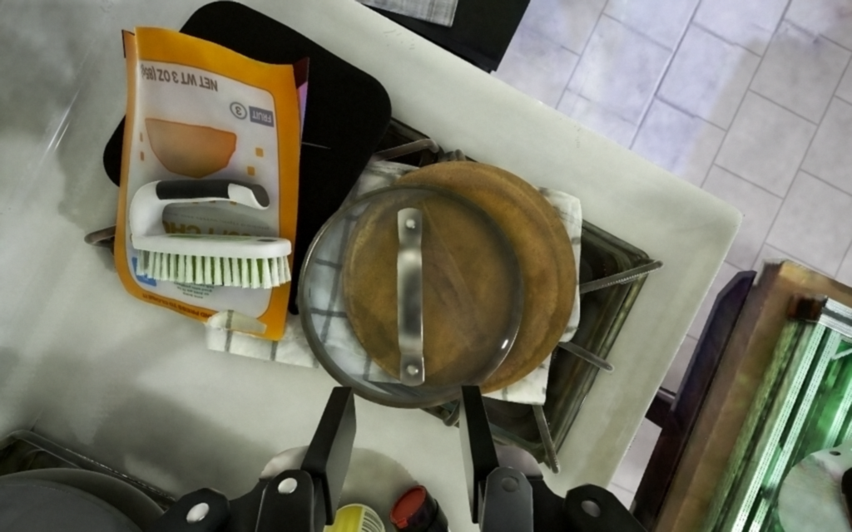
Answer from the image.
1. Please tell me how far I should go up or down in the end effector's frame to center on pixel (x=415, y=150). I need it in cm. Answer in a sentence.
The up/down offset of pixel (x=415, y=150) from the tool axis, in gripper coordinates, is 10 centimetres up.
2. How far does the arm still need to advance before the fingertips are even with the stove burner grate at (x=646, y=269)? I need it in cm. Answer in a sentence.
The remaining forward travel before the fingers are even with the stove burner grate at (x=646, y=269) is 15 centimetres.
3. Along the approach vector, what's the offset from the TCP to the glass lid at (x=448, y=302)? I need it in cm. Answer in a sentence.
The forward offset of the glass lid at (x=448, y=302) from the gripper's fingertips along the tool axis is 11 centimetres.
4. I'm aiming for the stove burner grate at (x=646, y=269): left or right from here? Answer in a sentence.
To center on the stove burner grate at (x=646, y=269), the arm must translate right.
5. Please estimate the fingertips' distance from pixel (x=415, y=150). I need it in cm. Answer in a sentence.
Distance from the claw tips to pixel (x=415, y=150) is estimated at 20 centimetres.
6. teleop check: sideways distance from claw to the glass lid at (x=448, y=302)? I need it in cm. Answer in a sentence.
Centering the tool tip on the glass lid at (x=448, y=302) calls for a sideways translation of 2 centimetres to the right.
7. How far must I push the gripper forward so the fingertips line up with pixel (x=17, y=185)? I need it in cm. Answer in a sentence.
The fingertips would draw even with pixel (x=17, y=185) after a forward move of 16 centimetres.
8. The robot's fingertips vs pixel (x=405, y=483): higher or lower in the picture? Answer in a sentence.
In the picture, the robot's fingertips appear higher than pixel (x=405, y=483).
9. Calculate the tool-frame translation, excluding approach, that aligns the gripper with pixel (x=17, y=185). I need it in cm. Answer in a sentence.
To line the gripper up with pixel (x=17, y=185) in its own frame, it should move 31 centimetres to the left and 7 centimetres up.
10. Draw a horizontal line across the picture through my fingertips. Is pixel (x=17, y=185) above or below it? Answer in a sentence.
Pixel (x=17, y=185) appears above the fingertips in the picture.
